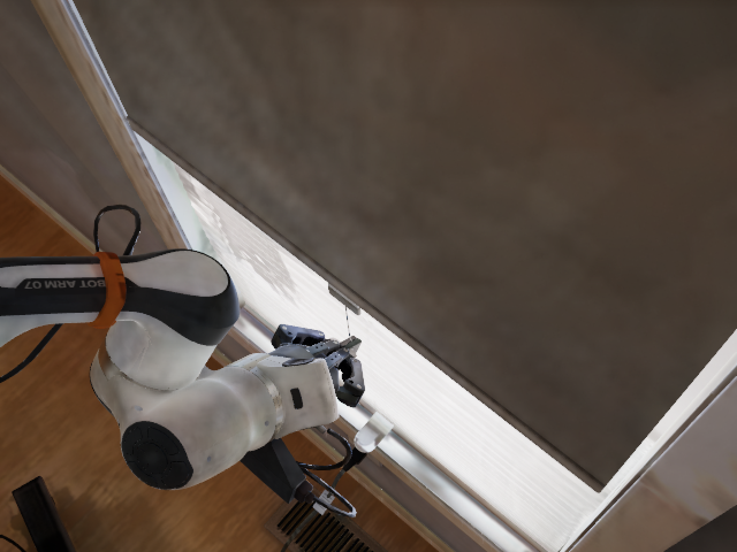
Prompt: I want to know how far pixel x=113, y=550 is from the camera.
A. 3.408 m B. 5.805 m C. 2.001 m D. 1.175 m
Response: C. 2.001 m

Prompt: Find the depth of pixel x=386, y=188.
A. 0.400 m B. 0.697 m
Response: B. 0.697 m

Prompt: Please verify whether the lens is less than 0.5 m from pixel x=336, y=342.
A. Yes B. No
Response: B. No

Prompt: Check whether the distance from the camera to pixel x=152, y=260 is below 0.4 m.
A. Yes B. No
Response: B. No

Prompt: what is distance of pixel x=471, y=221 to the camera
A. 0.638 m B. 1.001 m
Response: A. 0.638 m

